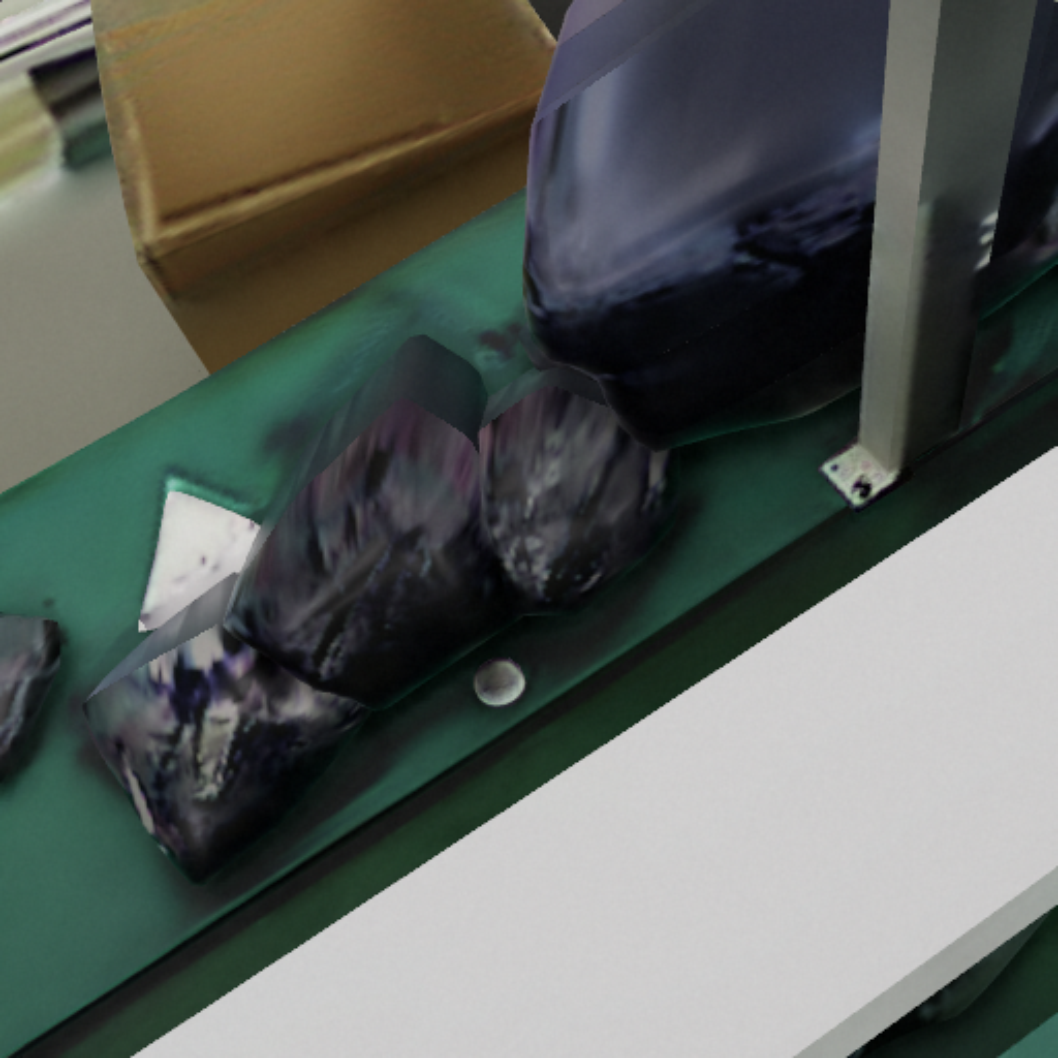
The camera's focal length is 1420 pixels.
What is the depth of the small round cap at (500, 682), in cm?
94.7
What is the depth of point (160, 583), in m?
1.01
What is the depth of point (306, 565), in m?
0.88
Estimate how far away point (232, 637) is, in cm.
88.5
